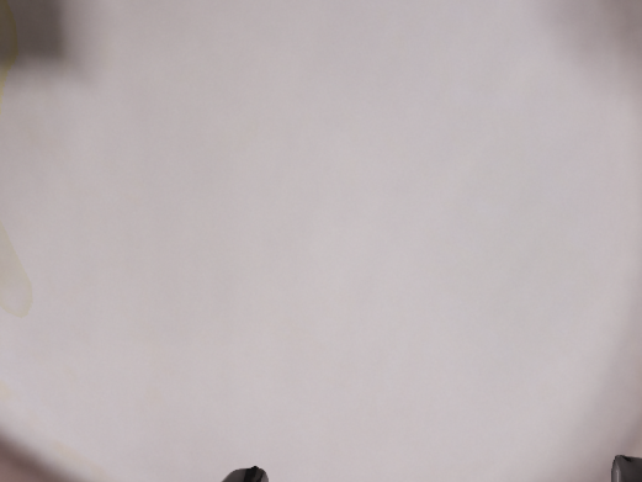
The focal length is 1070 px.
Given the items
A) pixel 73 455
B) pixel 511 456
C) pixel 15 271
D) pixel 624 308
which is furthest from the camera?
pixel 73 455

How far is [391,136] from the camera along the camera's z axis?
142mm

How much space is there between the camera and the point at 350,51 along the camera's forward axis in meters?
0.14

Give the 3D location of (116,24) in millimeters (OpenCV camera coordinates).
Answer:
(-29, -31, 154)

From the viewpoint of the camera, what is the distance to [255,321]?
171 millimetres

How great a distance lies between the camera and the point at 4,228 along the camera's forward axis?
188 millimetres

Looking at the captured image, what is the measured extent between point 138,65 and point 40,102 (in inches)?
0.86

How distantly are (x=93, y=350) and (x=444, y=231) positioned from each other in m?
0.08

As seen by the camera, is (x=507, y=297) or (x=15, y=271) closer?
(x=507, y=297)

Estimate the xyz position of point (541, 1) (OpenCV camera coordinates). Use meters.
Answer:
(0.026, -0.028, 0.124)

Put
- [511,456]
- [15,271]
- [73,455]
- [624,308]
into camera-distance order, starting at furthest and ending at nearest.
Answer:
[73,455] > [15,271] > [511,456] > [624,308]

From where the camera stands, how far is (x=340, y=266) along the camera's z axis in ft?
0.52

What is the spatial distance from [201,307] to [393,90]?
0.06 m

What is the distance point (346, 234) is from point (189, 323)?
0.126 feet

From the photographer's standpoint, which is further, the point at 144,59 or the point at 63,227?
the point at 63,227

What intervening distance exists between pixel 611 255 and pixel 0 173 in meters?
0.10

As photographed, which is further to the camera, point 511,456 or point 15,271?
point 15,271

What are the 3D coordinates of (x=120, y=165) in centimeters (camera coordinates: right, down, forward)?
(-3.1, -1.2, 16.8)

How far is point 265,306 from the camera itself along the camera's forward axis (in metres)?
0.17

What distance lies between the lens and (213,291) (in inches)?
6.78

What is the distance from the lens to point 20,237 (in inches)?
7.37

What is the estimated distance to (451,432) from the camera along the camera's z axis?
16.4 cm

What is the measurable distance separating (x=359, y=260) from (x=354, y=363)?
0.02 meters
